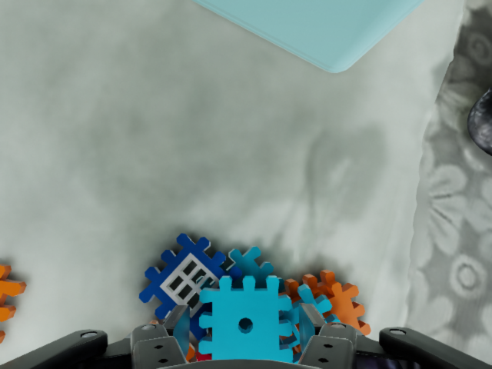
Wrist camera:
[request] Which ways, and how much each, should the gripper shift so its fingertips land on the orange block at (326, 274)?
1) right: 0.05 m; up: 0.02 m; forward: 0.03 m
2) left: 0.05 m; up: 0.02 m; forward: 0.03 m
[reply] 1) right: 0.05 m; up: 0.02 m; forward: 0.03 m
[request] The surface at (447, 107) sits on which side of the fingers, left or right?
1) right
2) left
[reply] 1) right
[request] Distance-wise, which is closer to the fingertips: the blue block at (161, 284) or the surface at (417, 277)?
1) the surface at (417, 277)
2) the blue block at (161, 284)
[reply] 2) the blue block at (161, 284)
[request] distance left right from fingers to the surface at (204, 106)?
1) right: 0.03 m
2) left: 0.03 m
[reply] 2) left: 0.03 m
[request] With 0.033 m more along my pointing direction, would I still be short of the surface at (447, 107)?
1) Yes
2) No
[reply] 1) Yes
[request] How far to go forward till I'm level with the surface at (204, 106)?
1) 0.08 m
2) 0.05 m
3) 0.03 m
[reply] 3) 0.03 m
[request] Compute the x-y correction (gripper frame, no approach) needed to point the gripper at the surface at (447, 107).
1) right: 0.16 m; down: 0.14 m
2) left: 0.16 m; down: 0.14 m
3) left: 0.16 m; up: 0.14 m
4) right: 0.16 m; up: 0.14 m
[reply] 4) right: 0.16 m; up: 0.14 m
